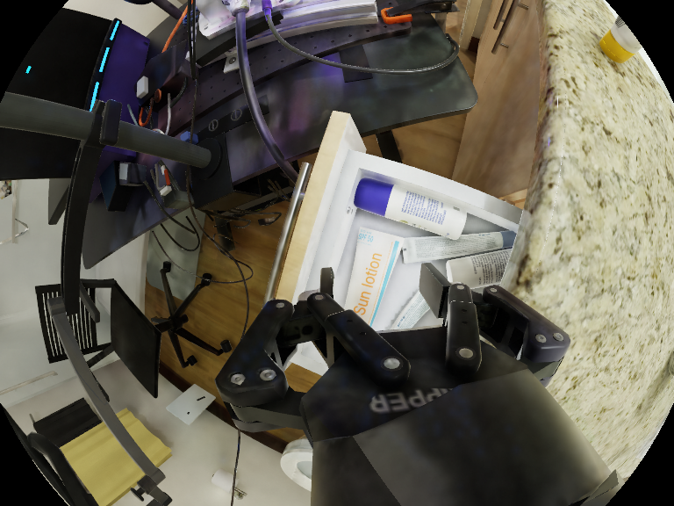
Please identify which of the spot at pixel 88,263 and the office chair at 130,325 is nearest the camera.
=> spot at pixel 88,263
Depth-wise, which is further back, the spot at pixel 232,123 or the flat tube at 441,246?
=> spot at pixel 232,123
What's the 3D distance the cord at 306,54 to the spot at pixel 405,325? Answer in inches. Leave out the unit.
=> 13.0
What depth does the camera see the white bottle at 429,218 at? Answer in inches. Leave out the unit.
=> 9.7
Find out if the cord at 306,54 is farther than 21 inches from the camera
Yes or no?
=> no
